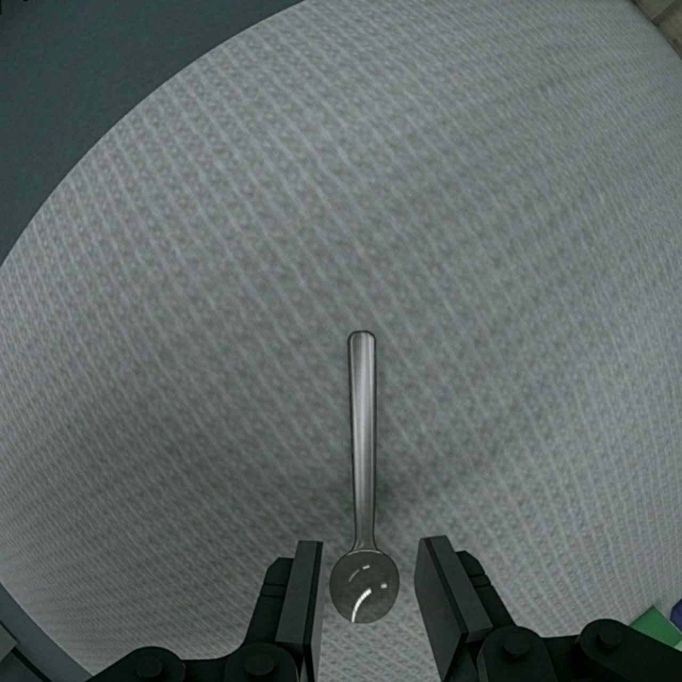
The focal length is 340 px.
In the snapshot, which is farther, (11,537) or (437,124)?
(11,537)

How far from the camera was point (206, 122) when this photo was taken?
0.11m

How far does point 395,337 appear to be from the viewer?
0.394 feet

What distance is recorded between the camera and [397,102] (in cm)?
11.3

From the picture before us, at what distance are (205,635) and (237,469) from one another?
0.13 m

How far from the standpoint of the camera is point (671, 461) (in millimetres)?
125

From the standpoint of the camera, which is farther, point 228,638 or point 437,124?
point 228,638

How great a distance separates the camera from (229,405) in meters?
0.12

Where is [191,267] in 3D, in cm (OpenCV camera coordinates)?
(-5.7, -2.8, 11.9)

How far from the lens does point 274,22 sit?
0.357ft

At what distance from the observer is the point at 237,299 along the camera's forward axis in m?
0.12

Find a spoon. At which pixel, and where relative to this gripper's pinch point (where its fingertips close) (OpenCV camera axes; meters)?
(358, 581), offset (-0.001, 0.045, 0.052)

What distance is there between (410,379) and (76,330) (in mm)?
145

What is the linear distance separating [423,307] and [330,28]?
0.14 m

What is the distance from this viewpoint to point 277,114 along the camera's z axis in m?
0.11

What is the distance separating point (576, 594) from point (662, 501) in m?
0.08

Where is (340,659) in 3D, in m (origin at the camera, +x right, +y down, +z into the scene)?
(0.000, 0.182, 0.135)
